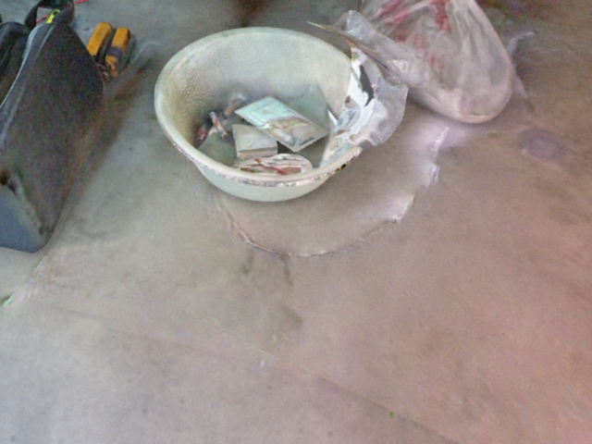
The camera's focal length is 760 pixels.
direct distance point 550,383–the clear plastic bag at 388,82 = 40.6 cm
the orange handled pliers at 106,28 observed depth = 108.4 cm
depth at point 38,371 = 79.4 cm
d(the orange handled pliers at 106,28, the pale green packet at 299,136) = 34.0 cm
dist point 38,371 to point 154,228 = 21.4 cm
the pale green packet at 299,136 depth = 97.7 cm
